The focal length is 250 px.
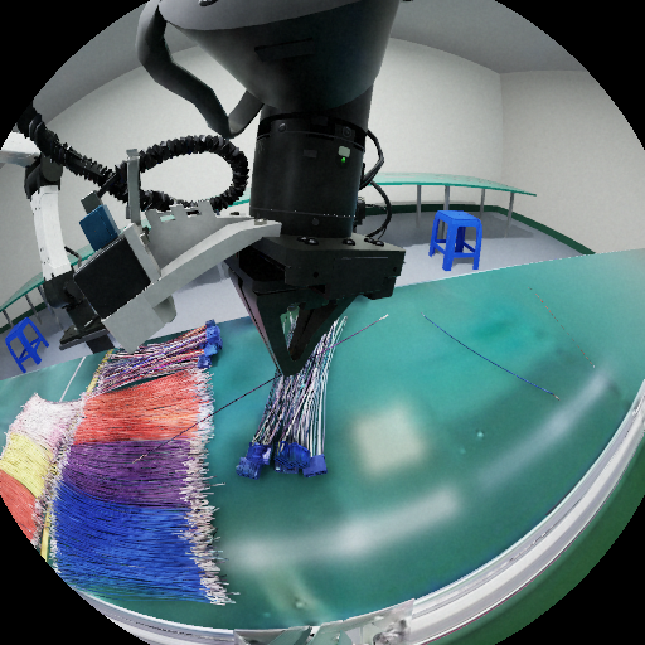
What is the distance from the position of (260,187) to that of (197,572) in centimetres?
27.0

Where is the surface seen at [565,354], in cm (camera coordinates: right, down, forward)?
(36.1, 4.8, 24.9)

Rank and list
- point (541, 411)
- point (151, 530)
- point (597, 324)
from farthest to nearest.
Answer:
point (597, 324)
point (541, 411)
point (151, 530)

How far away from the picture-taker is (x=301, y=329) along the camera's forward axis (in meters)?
0.170

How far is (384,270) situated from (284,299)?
0.049 meters

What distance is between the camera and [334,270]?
92 mm

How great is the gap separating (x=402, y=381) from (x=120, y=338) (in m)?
0.262

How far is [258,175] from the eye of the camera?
0.101m

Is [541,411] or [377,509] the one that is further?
[541,411]

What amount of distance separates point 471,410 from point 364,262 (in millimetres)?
220

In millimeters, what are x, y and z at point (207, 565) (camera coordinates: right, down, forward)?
(-90, 189, 116)

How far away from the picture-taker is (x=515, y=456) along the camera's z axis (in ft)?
0.553

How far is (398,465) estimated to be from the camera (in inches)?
7.55

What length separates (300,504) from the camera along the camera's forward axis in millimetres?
172

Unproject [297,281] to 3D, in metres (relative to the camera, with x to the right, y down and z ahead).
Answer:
(-0.008, -0.014, 0.086)

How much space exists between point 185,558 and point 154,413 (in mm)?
176

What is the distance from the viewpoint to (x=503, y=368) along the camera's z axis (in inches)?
9.99

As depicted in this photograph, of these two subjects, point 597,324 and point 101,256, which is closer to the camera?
point 101,256

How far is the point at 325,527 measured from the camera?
15.4cm

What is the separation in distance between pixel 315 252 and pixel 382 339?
0.260 meters

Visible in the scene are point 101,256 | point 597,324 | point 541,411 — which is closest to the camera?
point 101,256

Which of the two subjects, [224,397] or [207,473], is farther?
[224,397]

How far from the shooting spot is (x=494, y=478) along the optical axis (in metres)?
0.160
